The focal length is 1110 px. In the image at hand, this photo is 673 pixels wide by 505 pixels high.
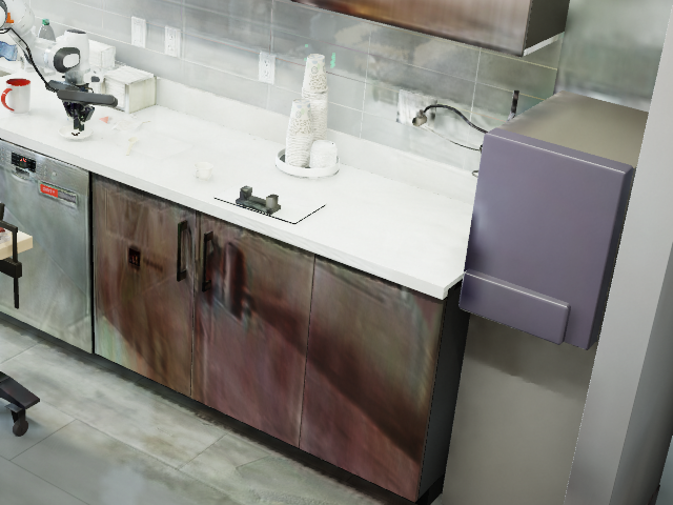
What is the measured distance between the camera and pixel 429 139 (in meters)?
3.716

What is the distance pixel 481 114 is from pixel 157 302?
1.275 metres

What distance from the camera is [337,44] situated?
3.791 metres

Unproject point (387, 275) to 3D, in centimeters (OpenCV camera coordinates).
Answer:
(14.9, 6.6, 324.1)

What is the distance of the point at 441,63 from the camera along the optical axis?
3.597 m

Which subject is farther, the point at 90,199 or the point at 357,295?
the point at 90,199

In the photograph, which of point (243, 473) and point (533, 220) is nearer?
point (533, 220)

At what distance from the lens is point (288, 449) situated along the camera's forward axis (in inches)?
150.87

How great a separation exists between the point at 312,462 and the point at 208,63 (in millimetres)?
1507

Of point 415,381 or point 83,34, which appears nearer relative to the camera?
point 415,381

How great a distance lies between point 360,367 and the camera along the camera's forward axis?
343.7cm

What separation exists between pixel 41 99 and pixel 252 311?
4.358 ft

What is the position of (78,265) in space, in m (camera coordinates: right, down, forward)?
(-0.923, 0.047, 3.979)

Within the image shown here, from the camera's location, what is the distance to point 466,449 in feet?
11.490

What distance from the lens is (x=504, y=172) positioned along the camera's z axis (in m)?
2.982

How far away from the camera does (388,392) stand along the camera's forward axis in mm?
3408

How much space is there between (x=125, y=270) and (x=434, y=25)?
1.411 meters
